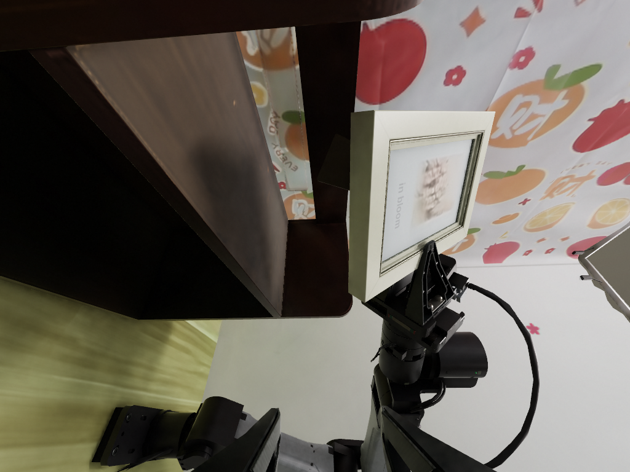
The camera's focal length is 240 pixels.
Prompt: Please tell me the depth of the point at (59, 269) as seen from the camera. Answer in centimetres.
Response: 29.3 centimetres

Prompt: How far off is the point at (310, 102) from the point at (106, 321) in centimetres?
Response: 43.3 centimetres

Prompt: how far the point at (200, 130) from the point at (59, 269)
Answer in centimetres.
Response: 29.3 centimetres

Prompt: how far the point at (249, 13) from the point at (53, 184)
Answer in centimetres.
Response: 37.0 centimetres

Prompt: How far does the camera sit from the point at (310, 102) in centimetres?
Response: 27.9 centimetres

